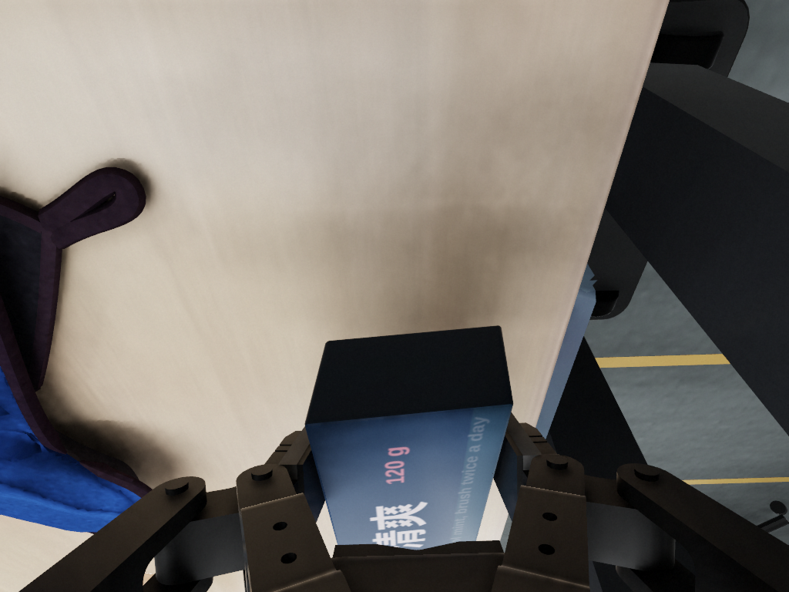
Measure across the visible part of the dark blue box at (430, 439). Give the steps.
Real size ≈ 5.2 cm
Opposite edges: (311, 450), (505, 433)
Size in the image = √((505 - 311)² + (450 - 433)²) = 195 px
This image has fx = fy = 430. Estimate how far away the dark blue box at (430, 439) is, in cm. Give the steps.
Depth = focal length × real size / size in the image = 430 × 5.2 / 195 = 11.5 cm
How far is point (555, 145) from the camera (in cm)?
13.0
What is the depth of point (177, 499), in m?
0.095
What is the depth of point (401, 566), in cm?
7.3
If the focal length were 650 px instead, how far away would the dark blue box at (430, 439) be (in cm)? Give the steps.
Depth = focal length × real size / size in the image = 650 × 5.2 / 195 = 17.3 cm
